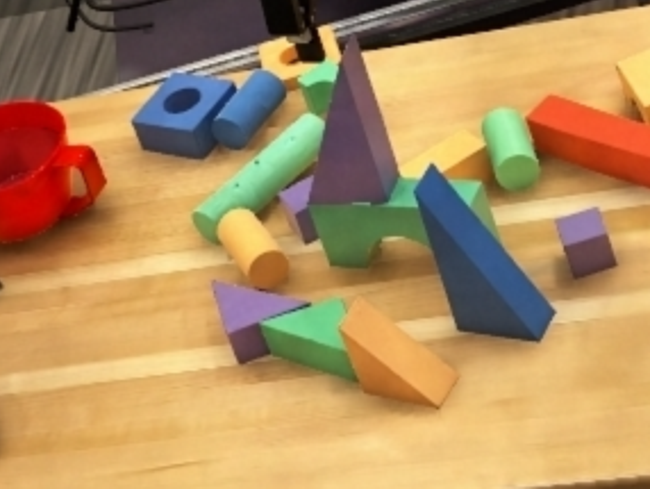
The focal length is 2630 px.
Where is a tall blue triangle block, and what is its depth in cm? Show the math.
Pixel: (485, 303)
Edges: (443, 286), (497, 241)
Size in pixels = sqrt((497 - 443)**2 + (286 - 241)**2) = 70 px
True size ~ 5.8 cm
Distance from the camera = focal length * true size / size in pixels = 2630 * 5.8 / 70 = 217.9 cm
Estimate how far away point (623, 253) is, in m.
2.18
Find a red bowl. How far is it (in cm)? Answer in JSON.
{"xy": [7, 194], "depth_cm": 239.5}
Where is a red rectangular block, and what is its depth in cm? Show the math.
Pixel: (617, 158)
Edges: (601, 172), (618, 116)
Size in pixels = sqrt((618 - 601)**2 + (172 - 116)**2) = 59 px
True size ~ 5.0 cm
Distance from the camera = focal length * true size / size in pixels = 2630 * 5.0 / 59 = 222.9 cm
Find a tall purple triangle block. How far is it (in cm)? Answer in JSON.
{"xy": [367, 158], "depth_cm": 218.5}
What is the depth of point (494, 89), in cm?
241.5
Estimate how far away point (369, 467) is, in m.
2.06
